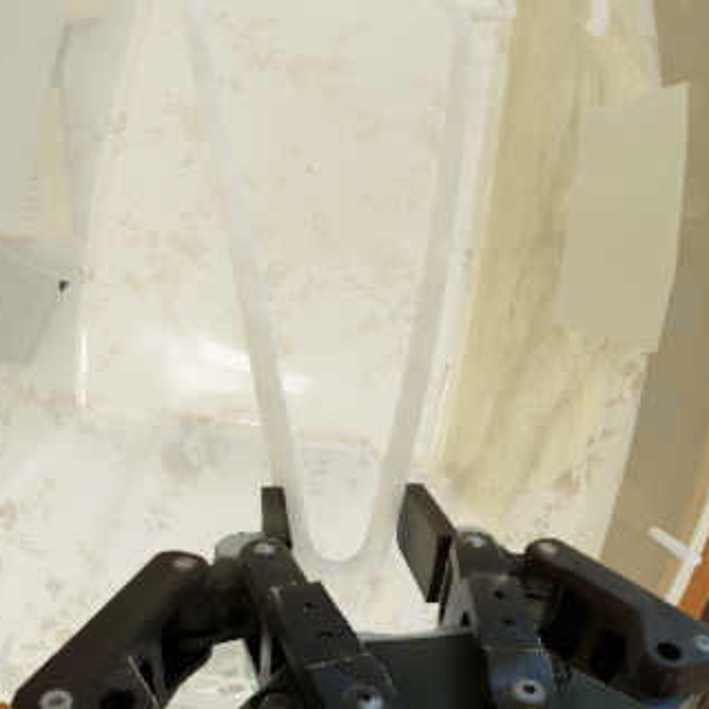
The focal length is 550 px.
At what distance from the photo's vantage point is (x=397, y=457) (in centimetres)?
16.5

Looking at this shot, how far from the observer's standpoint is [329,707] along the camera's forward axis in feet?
0.21

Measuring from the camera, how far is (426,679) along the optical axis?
0.269ft

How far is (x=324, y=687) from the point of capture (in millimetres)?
69

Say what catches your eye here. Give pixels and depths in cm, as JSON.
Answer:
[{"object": "white hanger", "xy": [433, 264], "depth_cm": 17.7}]

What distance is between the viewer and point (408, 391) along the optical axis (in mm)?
169

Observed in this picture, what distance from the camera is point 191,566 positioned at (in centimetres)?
10.7

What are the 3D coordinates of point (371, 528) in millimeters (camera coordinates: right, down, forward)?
(6, 53, 162)

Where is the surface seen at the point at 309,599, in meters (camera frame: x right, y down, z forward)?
(-0.007, 0.044, 0.092)

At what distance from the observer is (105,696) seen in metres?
0.07

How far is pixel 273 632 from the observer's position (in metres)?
0.09
